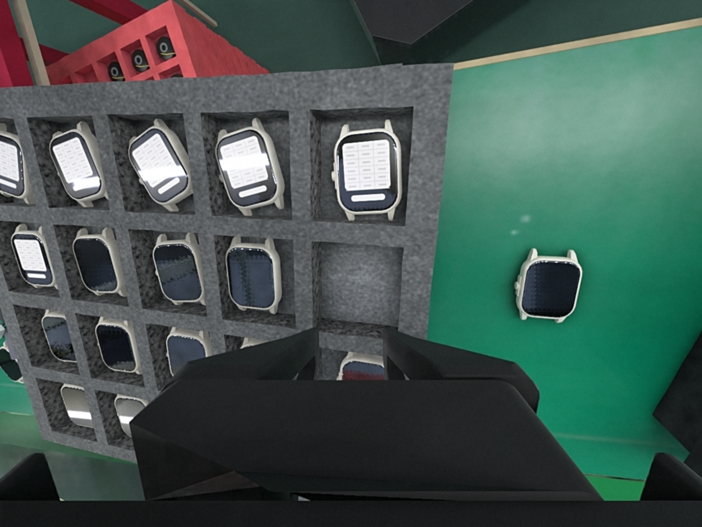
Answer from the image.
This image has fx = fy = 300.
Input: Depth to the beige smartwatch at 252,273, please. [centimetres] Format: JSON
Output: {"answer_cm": 20.7}
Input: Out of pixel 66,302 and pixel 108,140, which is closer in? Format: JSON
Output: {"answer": "pixel 108,140"}
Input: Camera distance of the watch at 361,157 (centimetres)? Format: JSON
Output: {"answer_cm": 17.1}
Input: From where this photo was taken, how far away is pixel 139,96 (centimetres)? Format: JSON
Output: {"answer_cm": 18.3}
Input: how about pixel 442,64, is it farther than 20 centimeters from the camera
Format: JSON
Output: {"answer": false}
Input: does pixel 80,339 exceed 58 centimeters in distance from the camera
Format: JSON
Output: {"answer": false}
